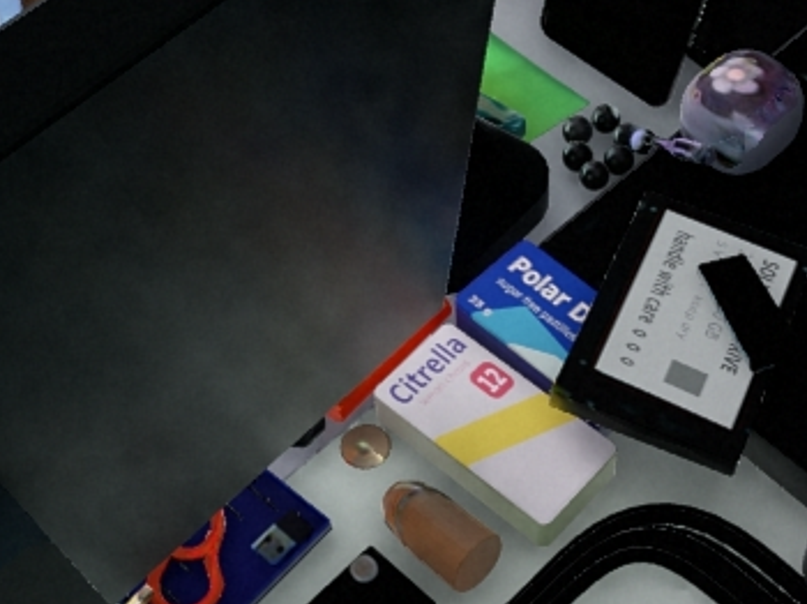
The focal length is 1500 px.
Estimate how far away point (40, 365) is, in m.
0.317
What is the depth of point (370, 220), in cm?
41.3
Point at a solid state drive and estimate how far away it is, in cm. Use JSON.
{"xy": [679, 353], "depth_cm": 54.4}
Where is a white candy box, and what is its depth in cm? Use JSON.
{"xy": [503, 429], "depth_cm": 55.4}
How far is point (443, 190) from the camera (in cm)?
44.4
